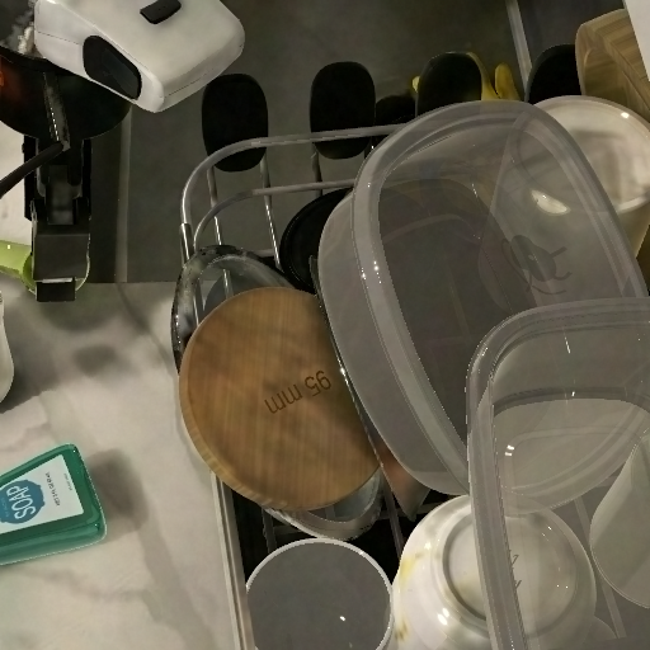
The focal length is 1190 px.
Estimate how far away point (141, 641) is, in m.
0.593
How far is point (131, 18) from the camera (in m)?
0.517
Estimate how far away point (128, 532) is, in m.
0.626
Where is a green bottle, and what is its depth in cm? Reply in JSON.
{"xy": [34, 507], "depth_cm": 59.7}
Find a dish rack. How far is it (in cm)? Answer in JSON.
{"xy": [239, 136], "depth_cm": 64.2}
